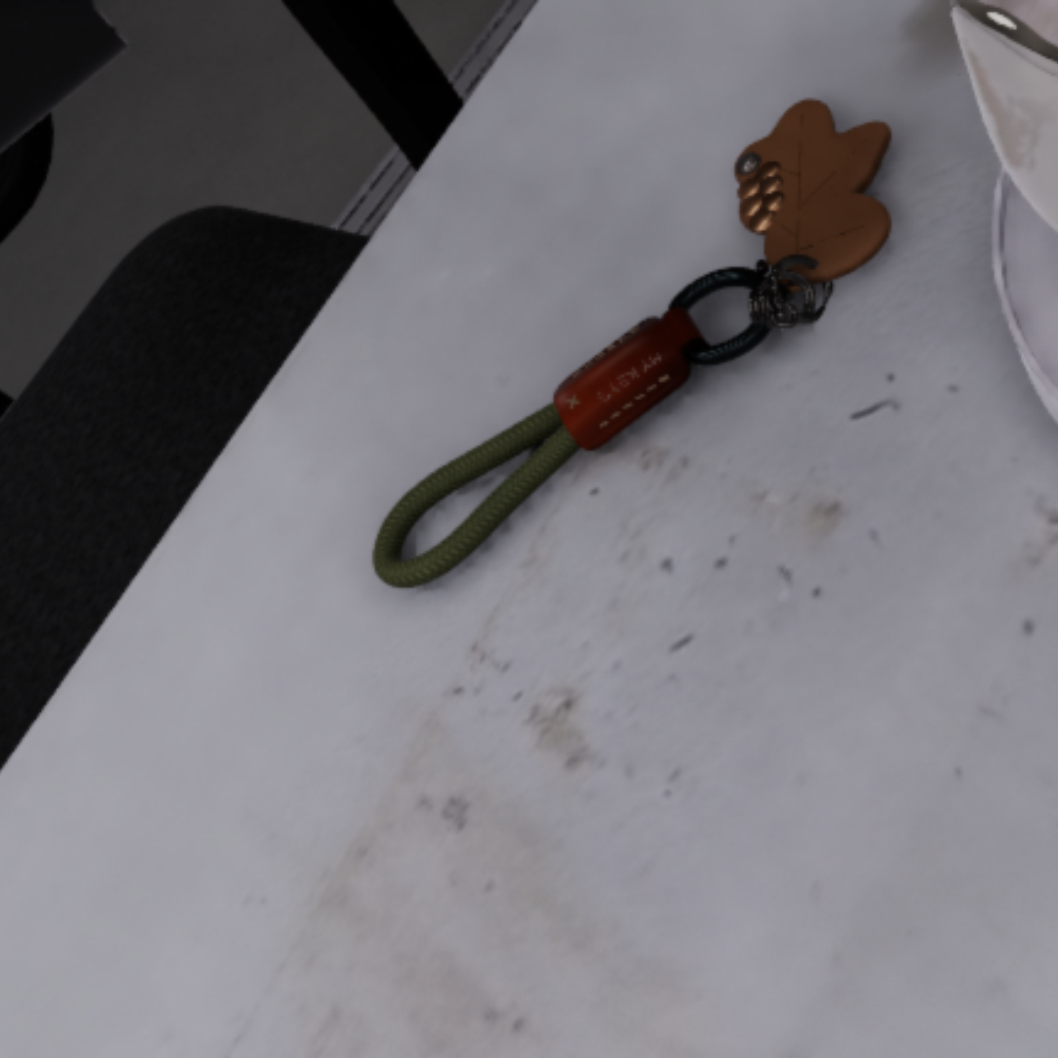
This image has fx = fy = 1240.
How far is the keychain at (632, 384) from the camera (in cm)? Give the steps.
True span ~ 15.7 cm
Endpoints: (451, 570), (887, 125)
Apparent span = sqrt((887 - 451)**2 + (570 - 125)**2) = 623 px
Depth = focal length * true span / apparent span = 1240 * 15.7 / 623 = 31.2 cm
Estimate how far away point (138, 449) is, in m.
0.790
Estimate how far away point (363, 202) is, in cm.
156.8
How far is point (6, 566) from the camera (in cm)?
79.9
